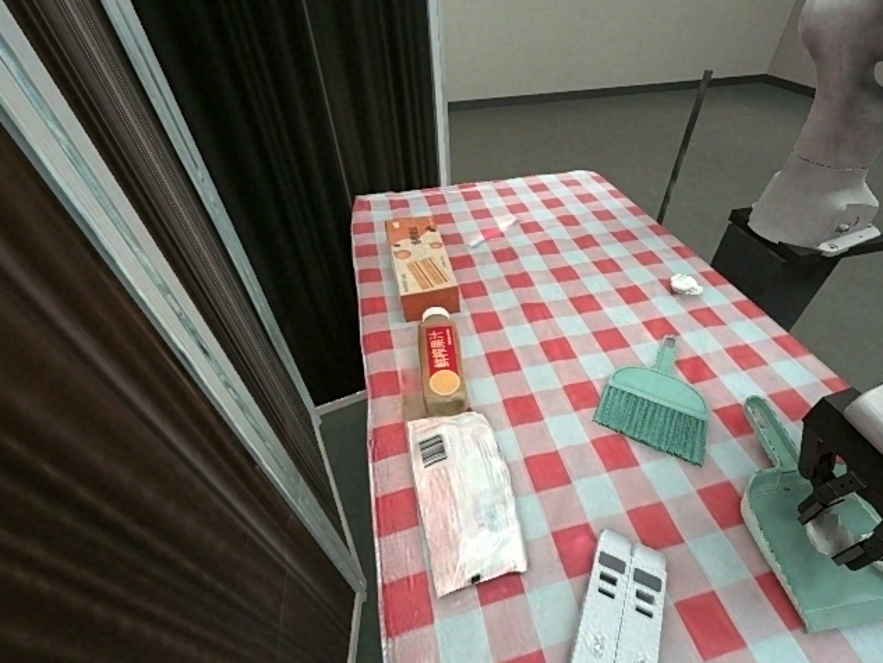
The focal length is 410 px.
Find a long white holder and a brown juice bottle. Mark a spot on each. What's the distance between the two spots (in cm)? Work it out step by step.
Long white holder: at (601, 658), depth ≈ 31.1 cm
Brown juice bottle: at (434, 377), depth ≈ 48.2 cm
Gap in the image plane ≈ 23.7 cm
Depth gap = 48.2 - 31.1 = 17.1 cm
Total distance = sqrt(gap in the image plane^2 + depth gap^2) = sqrt(23.7^2 + 17.1^2) = 29.2 cm
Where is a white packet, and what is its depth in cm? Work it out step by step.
Position in the image: (455, 498)
Opposite edges: (451, 416), (482, 580)
Size in the image = sqrt((482 - 451)^2 + (580 - 416)^2) = 167 px
Physical size ≈ 16.7 cm
Depth = focal length * physical size / size in the image = 410 * 16.7 / 167 = 41.0 cm
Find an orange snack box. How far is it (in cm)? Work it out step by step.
Position in the image: (427, 250)
Opposite edges: (393, 273), (448, 260)
Size in the image = sqrt((448 - 393)^2 + (273 - 260)^2) = 57 px
Physical size ≈ 8.9 cm
Depth = focal length * physical size / size in the image = 410 * 8.9 / 57 = 64.0 cm
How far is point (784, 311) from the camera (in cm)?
83.4
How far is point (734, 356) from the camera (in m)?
0.558
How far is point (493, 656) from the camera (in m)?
0.325
